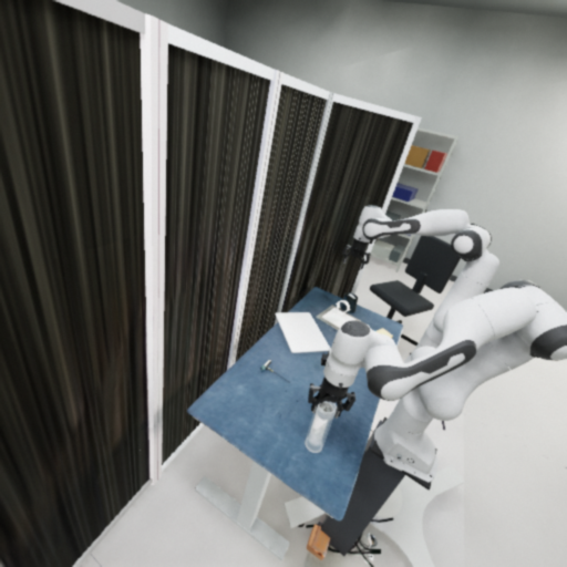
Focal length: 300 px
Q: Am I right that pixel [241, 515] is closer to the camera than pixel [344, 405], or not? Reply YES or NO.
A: NO
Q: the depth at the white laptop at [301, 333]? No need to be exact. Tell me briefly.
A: 1.52 metres.
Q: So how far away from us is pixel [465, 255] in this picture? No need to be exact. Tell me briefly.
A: Close to 1.16 metres.
